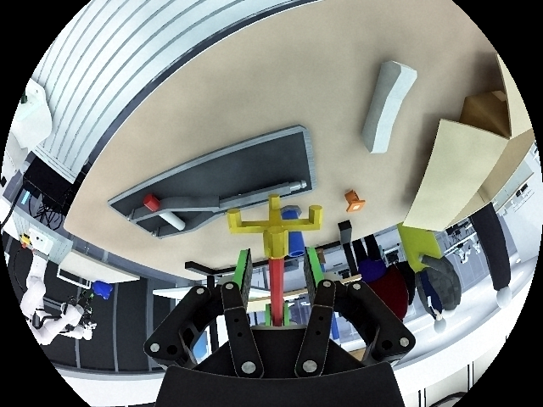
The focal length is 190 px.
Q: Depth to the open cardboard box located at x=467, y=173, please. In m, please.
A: 0.184 m from the camera.
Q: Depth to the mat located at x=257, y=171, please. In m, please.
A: 0.248 m from the camera.
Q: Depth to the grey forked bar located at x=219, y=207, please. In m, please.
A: 0.268 m from the camera.
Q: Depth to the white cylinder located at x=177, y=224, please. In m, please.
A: 0.300 m from the camera.
